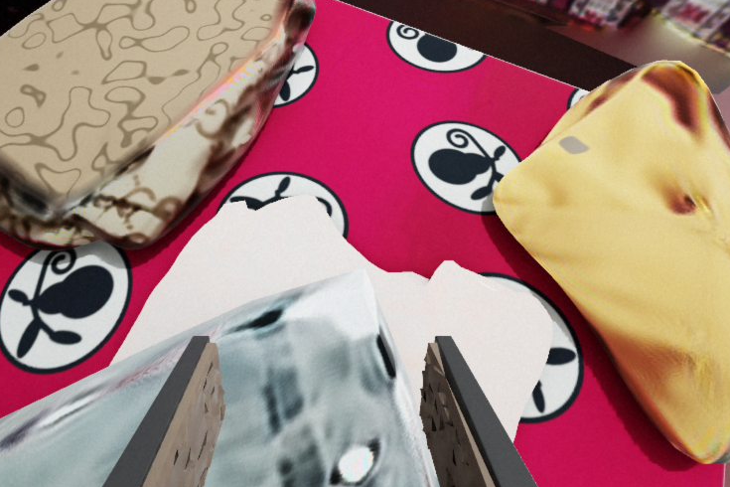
The point at column 295, row 405 is how far from the camera? 184 millimeters
Where does the folded patterned clothing @ column 97, row 62 sit laterally compared with the fingertips? left 233 millimeters
The point at column 113, row 94 — how much sideways and how much up or down to line up? left 207 millimeters and up 60 millimeters
how much distance between gripper fingers and the folded yellow garment @ column 674, row 325 296 millimeters
Tell me the gap between the fingertips and the point at column 289, row 229. 233 millimeters
remaining gripper advance to the folded patterned clothing @ column 97, row 62? 317 millimeters
